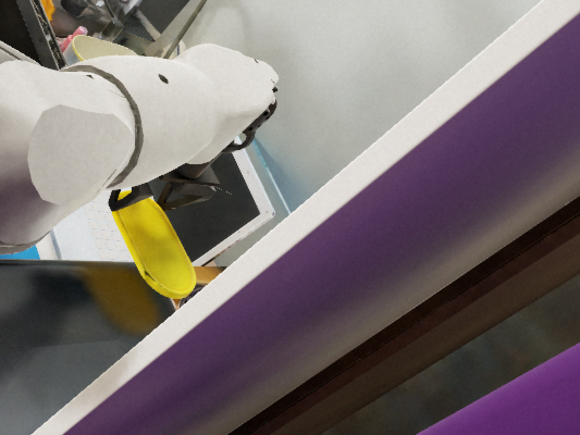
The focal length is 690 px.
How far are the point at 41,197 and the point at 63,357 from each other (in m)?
0.41

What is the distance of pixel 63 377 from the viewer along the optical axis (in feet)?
2.38

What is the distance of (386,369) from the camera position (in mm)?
820

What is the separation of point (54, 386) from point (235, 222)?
465mm

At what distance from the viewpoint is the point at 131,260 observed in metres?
1.13

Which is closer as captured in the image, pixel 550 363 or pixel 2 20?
pixel 550 363

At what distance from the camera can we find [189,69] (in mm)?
620

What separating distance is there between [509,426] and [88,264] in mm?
698

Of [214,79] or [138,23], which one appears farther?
[138,23]

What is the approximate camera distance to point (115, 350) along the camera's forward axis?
0.80 meters

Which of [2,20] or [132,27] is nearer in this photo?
[2,20]

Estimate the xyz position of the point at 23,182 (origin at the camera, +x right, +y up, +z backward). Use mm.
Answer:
(-144, 19, -374)

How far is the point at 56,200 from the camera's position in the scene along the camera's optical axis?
15.65 inches

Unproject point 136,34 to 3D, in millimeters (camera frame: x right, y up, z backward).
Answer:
(-300, 358, -1354)

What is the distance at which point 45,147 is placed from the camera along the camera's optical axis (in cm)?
38.5

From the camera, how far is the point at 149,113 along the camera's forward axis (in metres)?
0.52

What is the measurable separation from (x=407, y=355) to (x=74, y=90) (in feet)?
1.69
